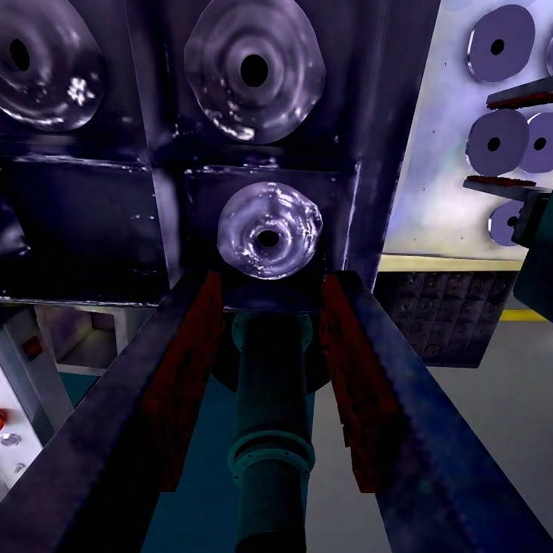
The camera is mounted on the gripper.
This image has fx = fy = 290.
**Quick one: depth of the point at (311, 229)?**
approx. 11.1 cm

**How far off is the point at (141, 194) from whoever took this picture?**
approx. 11.1 cm

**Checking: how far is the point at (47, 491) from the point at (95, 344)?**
approx. 95.6 cm

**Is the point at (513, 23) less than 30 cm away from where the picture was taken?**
yep

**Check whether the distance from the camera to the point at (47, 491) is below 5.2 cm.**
yep

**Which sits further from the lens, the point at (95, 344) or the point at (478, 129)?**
the point at (95, 344)

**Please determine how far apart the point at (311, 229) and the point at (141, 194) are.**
approx. 6.7 cm

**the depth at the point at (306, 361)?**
approx. 94.3 cm

